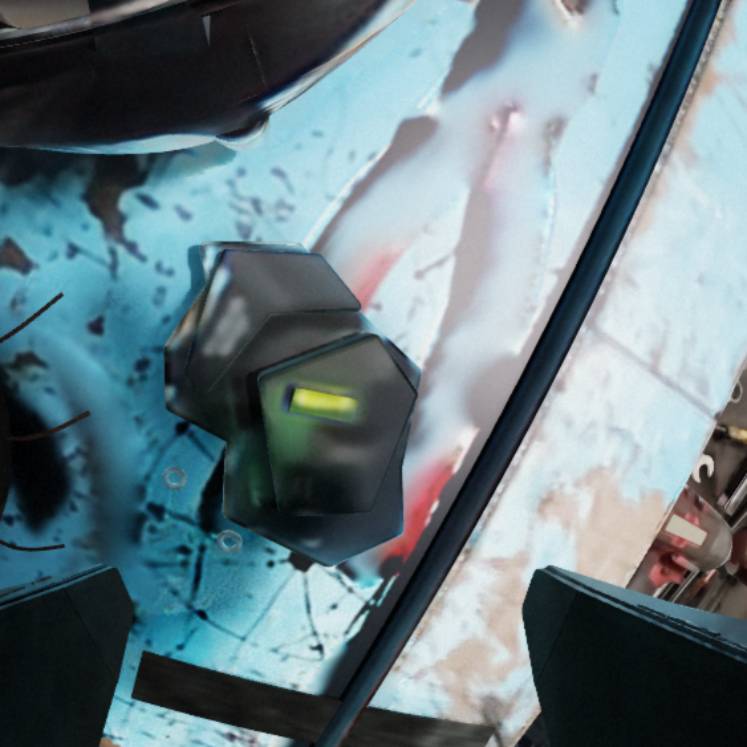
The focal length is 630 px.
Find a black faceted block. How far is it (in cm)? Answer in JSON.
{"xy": [325, 467], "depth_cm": 14.6}
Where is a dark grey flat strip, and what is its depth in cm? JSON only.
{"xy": [243, 693], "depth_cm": 17.7}
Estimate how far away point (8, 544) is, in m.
0.153
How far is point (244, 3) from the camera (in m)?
0.075
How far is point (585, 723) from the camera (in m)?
0.069
